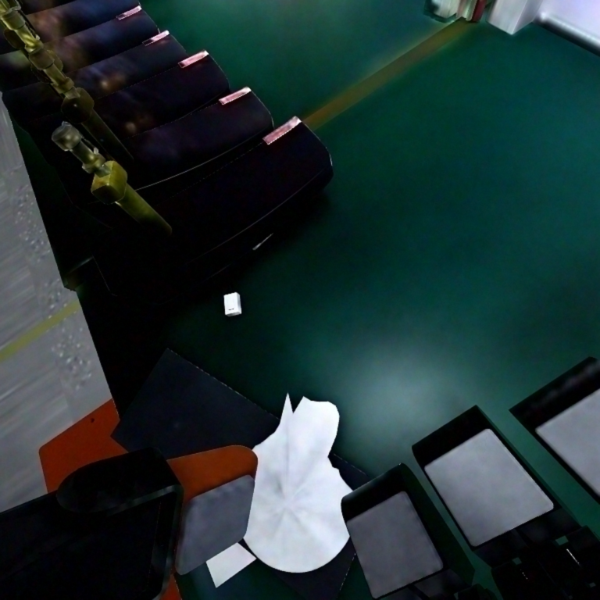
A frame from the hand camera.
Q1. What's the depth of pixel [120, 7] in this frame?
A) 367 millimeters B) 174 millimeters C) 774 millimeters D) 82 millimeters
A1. A)

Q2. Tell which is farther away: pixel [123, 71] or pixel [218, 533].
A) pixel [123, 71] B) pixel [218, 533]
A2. A)

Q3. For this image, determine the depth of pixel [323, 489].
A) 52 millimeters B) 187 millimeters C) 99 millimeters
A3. B)

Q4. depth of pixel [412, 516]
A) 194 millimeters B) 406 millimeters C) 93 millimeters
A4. C)

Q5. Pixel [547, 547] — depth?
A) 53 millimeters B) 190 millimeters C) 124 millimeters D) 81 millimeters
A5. D)

